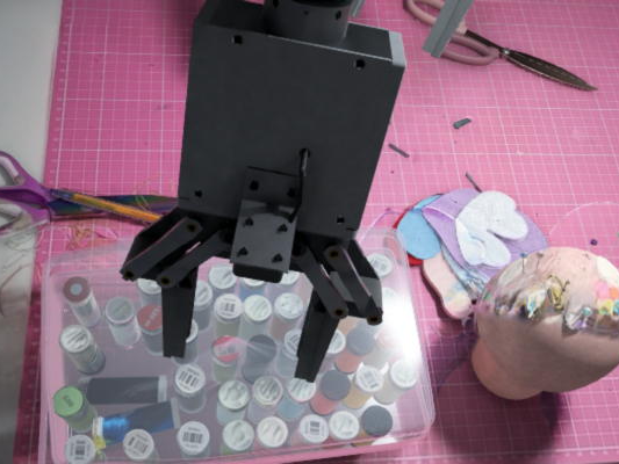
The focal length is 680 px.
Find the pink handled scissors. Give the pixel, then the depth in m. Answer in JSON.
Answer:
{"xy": [463, 37], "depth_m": 0.638}

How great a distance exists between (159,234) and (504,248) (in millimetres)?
284

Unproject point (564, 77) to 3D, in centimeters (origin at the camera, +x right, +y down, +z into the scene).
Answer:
(23.9, -14.5, 63.8)

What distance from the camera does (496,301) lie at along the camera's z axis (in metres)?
0.426

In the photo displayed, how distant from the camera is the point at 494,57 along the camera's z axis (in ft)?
2.084

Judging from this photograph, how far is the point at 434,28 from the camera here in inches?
17.09

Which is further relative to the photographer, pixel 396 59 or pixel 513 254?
pixel 513 254

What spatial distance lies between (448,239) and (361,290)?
0.657 feet

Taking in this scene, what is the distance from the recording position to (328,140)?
30.4cm

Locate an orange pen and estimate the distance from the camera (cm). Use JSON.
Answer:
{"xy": [109, 205], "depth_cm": 50.5}

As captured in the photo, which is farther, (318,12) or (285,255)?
(285,255)

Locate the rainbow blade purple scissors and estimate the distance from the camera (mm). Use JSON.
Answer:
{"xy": [9, 205], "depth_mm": 500}

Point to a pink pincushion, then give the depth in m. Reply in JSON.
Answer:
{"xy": [526, 349], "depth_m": 0.407}

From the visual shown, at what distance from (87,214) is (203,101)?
0.812ft

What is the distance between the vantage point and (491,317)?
0.427m

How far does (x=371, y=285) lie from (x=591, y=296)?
12.5 centimetres

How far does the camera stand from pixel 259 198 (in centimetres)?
32.1

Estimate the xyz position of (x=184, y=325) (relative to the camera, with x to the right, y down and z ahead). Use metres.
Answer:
(-0.072, 0.054, 0.387)

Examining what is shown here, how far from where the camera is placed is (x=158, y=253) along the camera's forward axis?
0.350 meters

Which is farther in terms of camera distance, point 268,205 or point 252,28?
point 268,205

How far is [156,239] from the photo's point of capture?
0.379 meters
